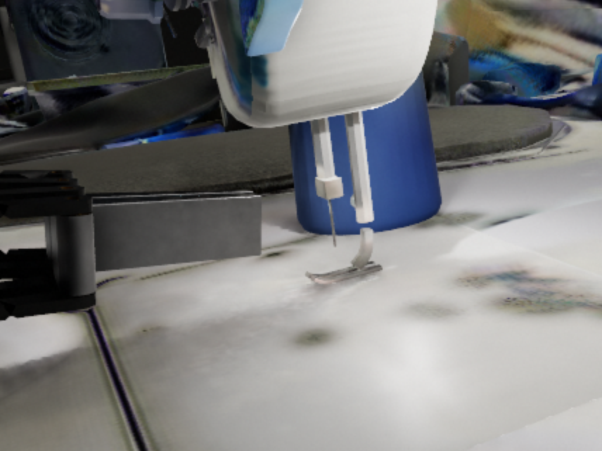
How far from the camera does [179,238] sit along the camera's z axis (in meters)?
0.28

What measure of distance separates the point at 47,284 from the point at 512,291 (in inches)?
6.54

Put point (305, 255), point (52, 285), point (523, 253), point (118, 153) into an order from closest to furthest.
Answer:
point (52, 285) → point (523, 253) → point (305, 255) → point (118, 153)

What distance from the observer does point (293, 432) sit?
0.677ft

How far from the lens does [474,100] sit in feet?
2.35

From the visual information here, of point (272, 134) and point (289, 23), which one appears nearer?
point (289, 23)

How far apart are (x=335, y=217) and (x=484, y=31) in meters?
0.55

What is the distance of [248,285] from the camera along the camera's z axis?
0.33 meters

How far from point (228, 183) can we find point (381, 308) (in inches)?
8.99

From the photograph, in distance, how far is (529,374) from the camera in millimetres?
217

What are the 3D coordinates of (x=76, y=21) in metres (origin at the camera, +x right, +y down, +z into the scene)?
(-0.307, -0.280, 1.067)

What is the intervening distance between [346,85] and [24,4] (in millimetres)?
907

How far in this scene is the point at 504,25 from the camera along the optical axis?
84.6cm

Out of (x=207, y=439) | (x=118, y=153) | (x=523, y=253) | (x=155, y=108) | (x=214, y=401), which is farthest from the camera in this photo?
(x=155, y=108)

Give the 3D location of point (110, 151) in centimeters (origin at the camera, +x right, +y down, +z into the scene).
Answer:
(-16.4, -6.4, 66.8)

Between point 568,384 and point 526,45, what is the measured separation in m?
0.74

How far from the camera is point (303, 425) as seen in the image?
20.9 cm

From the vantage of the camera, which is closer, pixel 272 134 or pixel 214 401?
pixel 214 401

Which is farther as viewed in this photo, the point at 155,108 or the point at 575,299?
the point at 155,108

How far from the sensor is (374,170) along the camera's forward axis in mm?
368

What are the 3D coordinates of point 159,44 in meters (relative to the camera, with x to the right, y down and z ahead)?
(-0.203, -0.262, 1.110)

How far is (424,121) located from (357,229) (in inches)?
2.54

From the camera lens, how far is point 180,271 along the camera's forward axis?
36.0 cm
